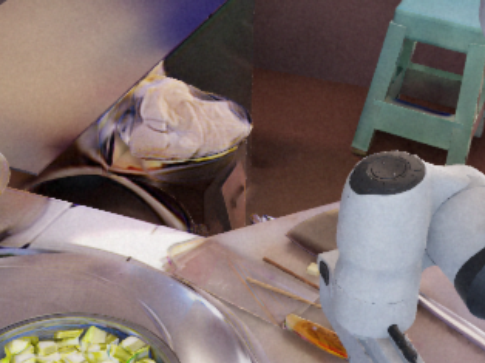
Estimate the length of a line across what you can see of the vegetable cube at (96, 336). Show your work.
Physical span: about 3.1 cm
Endpoints: (81, 339), (110, 335)
Span in pixels = sqrt((110 - 81)^2 + (339 - 335)^2) = 29 px
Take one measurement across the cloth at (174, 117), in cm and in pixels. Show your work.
Physical span: about 20.0 cm
Endpoints: (134, 117), (239, 117)
Span in pixels = 239 - 134 = 105 px
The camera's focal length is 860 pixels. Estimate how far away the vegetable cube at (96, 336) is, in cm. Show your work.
Distance from the camera = focal length * physical span / span in pixels = 860 * 3.1 / 29 = 91.9 cm
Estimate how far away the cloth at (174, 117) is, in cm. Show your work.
Distance from the camera = focal length * physical span / span in pixels = 860 * 20.0 / 105 = 163.8 cm
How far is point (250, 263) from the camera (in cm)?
121.8
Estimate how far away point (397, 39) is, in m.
2.499
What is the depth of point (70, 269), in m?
1.118
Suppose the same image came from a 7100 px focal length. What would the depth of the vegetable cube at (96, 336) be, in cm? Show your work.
Distance from the camera = focal length * physical span / span in pixels = 7100 * 3.1 / 29 = 759.0 cm
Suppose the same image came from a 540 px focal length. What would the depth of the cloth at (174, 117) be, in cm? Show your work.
Distance from the camera = focal length * physical span / span in pixels = 540 * 20.0 / 105 = 102.9 cm
